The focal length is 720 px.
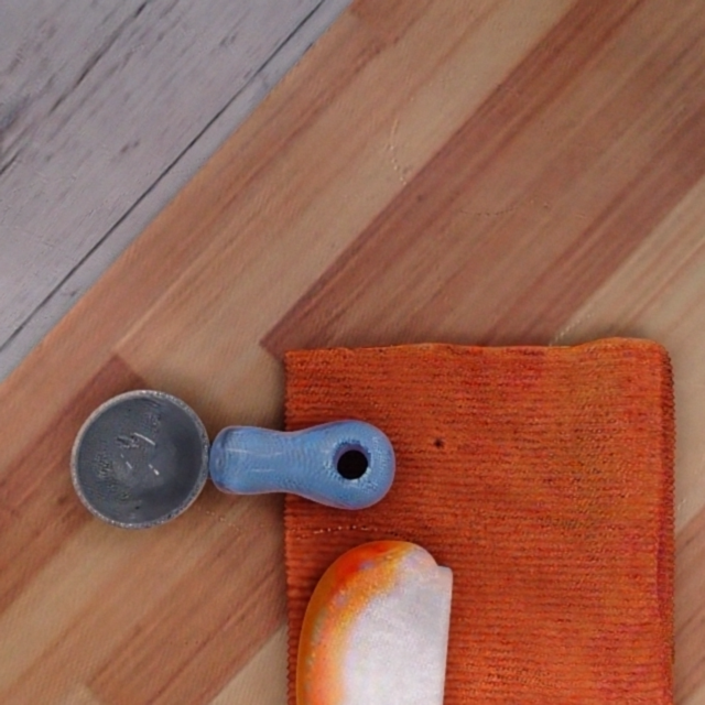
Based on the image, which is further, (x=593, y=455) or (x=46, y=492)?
(x=46, y=492)

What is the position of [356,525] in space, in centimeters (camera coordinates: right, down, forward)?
(0.1, 4.8, 19.8)

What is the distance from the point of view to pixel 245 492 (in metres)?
0.19

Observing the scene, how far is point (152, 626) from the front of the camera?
0.21 metres

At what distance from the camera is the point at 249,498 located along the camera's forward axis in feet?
0.68

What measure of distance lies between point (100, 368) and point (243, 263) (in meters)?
0.05

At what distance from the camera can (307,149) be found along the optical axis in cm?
21.2

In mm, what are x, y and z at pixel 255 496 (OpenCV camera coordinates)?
(-28, 41, 206)

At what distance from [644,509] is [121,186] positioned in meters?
0.16

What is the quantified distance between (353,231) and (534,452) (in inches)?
3.15

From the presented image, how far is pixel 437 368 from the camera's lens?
0.20 metres

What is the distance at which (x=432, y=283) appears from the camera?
0.674 feet

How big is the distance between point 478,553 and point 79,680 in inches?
4.71

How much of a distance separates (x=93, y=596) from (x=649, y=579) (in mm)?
153

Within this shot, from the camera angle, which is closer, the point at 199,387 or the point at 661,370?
the point at 661,370

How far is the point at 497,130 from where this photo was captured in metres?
0.21

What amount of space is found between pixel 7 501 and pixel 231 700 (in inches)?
3.43

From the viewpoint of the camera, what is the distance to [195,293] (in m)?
0.21

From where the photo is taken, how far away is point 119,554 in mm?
208

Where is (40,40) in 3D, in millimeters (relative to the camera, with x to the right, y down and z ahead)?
(-56, -56, 131)

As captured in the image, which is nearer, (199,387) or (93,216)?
(93,216)
